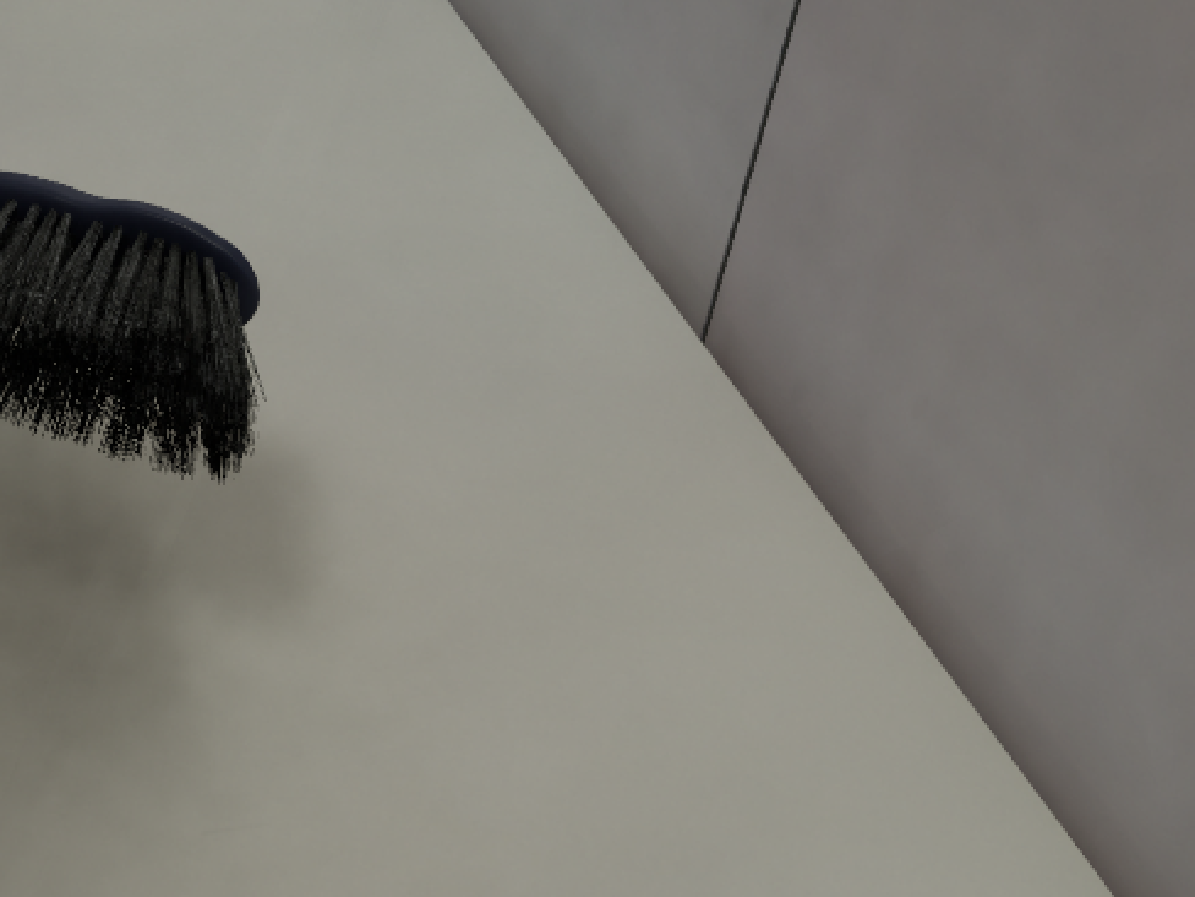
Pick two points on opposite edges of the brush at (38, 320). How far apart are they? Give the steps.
Real span ≈ 7.7 cm
Edge pixels: (6, 418), (81, 191)
Span in pixels = sqrt((81 - 6)^2 + (418 - 191)^2) = 239 px
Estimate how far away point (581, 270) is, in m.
0.869
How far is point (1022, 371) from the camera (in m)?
0.648
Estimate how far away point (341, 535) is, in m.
0.695
